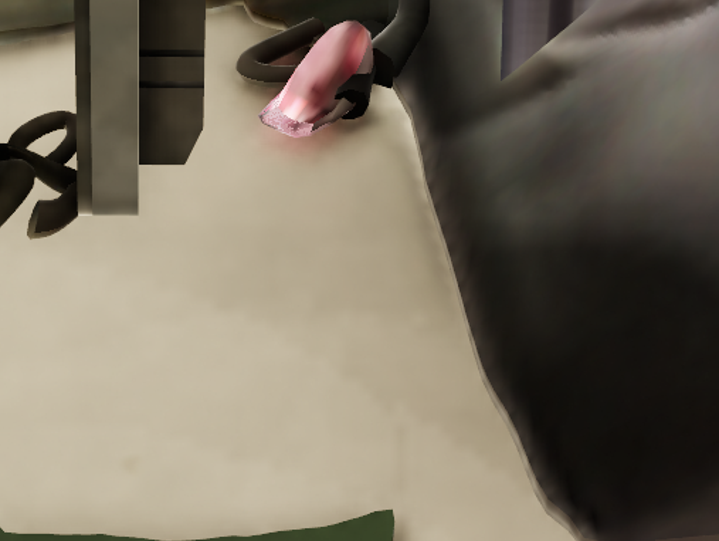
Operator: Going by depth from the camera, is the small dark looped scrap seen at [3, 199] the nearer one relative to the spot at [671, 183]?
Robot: yes
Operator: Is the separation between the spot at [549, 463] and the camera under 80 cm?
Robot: yes
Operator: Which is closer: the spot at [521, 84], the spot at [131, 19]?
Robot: The closer one is the spot at [131, 19].
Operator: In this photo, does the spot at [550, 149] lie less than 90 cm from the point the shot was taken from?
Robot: yes
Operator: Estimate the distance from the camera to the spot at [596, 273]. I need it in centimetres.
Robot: That's 35.8 cm.
